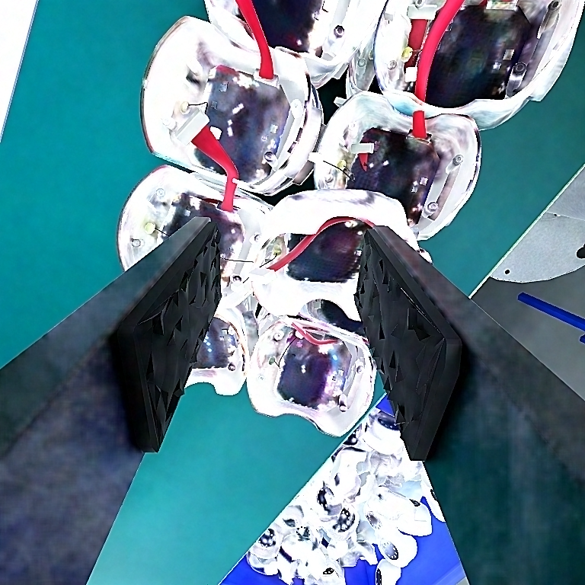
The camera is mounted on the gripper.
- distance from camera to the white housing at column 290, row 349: 9.9 inches
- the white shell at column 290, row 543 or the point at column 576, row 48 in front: the point at column 576, row 48
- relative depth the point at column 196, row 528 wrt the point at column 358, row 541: -12.3 inches
